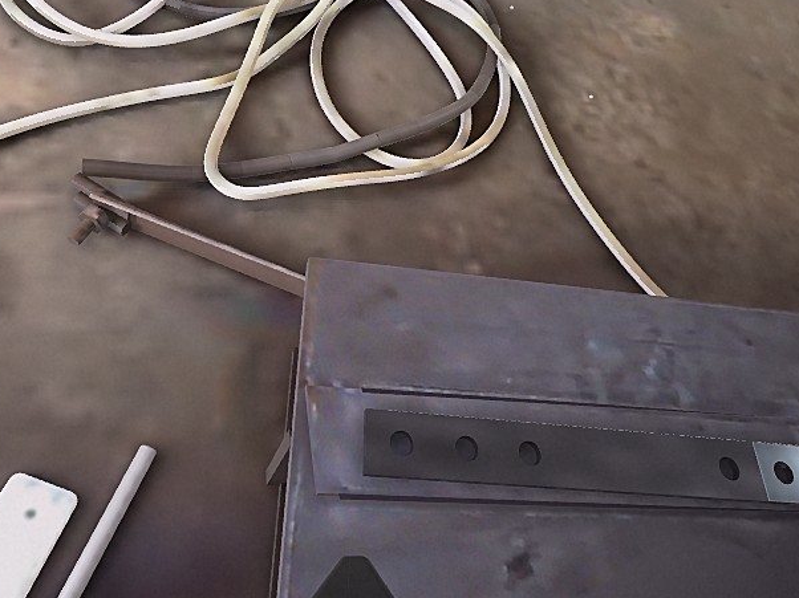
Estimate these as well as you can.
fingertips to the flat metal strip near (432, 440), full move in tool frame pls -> right 3.5 cm, down 7.3 cm, forward 20.1 cm
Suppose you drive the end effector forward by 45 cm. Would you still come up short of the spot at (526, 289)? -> no
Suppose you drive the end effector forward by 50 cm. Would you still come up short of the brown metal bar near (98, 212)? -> no
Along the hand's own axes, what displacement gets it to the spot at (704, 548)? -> right 17.1 cm, down 13.2 cm, forward 20.6 cm
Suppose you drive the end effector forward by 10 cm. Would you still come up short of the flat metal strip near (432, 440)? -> yes
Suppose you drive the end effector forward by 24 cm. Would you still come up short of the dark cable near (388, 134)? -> yes
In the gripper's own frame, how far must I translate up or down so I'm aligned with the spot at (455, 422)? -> down 6.7 cm
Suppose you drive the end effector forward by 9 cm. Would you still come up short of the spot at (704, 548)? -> yes
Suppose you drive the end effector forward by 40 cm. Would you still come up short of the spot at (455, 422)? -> no
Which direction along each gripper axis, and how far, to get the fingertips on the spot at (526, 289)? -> right 9.7 cm, down 1.7 cm, forward 27.7 cm
